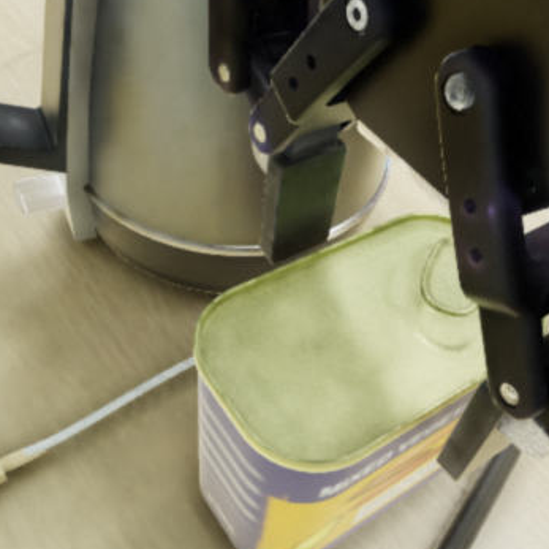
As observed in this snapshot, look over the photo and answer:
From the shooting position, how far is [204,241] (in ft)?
0.85

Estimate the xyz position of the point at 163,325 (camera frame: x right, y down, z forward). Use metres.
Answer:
(-0.044, 0.021, 0.273)

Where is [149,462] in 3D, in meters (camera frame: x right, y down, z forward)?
(-0.043, 0.065, 0.233)

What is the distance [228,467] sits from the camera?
180 mm

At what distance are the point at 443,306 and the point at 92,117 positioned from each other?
5.72 inches

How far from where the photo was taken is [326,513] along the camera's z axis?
0.579ft

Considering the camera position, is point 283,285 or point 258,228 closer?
point 283,285

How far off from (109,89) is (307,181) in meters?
0.09

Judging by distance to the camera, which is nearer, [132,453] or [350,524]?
[350,524]

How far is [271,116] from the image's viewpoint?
0.16 metres

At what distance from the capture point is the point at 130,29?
21.9 centimetres

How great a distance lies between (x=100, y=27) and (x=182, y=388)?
0.417 feet

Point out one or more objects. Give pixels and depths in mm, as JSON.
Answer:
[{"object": "tin can", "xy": [265, 491], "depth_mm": 167}]

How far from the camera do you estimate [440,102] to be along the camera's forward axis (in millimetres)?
107

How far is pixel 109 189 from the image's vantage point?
0.26m

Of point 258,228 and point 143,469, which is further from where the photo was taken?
point 258,228

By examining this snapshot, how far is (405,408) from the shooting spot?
162 mm

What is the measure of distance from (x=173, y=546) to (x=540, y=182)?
167mm
